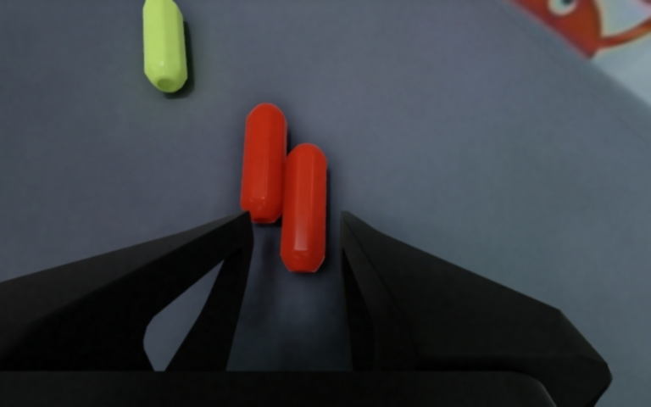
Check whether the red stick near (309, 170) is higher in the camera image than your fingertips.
Yes.
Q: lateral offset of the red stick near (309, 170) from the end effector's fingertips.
Right by 4 millimeters.
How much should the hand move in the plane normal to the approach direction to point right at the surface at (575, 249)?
Right by 121 millimeters / down by 21 millimeters.
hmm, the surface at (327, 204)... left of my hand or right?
Right.
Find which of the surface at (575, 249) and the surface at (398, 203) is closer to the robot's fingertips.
The surface at (398, 203).
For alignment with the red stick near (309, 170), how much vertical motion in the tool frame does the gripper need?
Up by 13 millimeters.
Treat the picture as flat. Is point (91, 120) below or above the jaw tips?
Above.
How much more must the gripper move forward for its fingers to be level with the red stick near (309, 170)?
~22 millimeters.
